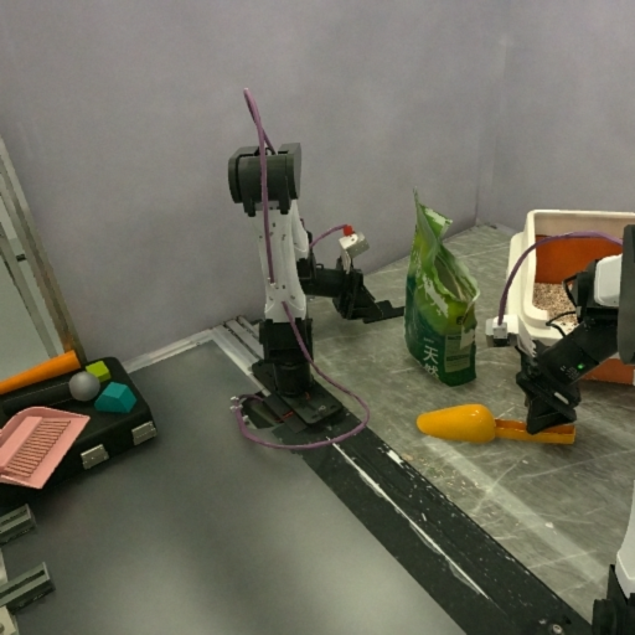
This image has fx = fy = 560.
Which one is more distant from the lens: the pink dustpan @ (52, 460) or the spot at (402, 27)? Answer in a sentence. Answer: Between the pink dustpan @ (52, 460) and the spot at (402, 27), the greater distance from the camera belongs to the spot at (402, 27).
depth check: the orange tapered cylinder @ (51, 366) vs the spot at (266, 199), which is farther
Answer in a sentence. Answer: Between the orange tapered cylinder @ (51, 366) and the spot at (266, 199), the one lying at greater depth is the orange tapered cylinder @ (51, 366).
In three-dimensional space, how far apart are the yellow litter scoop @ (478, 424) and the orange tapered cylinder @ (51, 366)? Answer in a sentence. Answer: The direct distance between the yellow litter scoop @ (478, 424) and the orange tapered cylinder @ (51, 366) works out to 714 millimetres.
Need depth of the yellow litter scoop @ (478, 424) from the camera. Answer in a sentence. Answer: The z-distance from the camera to the yellow litter scoop @ (478, 424) is 849 millimetres.
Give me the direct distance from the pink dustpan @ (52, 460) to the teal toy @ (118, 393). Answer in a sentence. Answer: The pink dustpan @ (52, 460) and the teal toy @ (118, 393) are 132 millimetres apart.
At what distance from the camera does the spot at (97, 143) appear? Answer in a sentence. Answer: The distance from the camera to the spot at (97, 143) is 910 millimetres.
